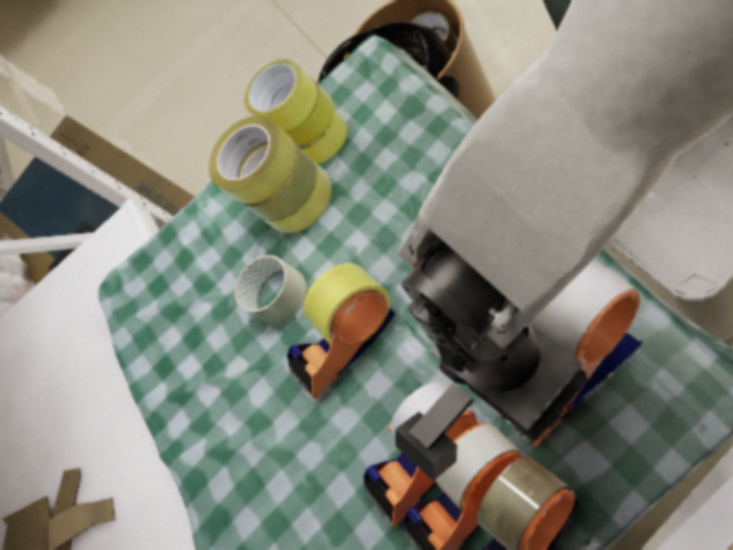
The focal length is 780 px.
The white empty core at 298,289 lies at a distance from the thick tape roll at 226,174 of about 18.4 centimeters.
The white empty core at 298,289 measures 9.6 centimeters across.
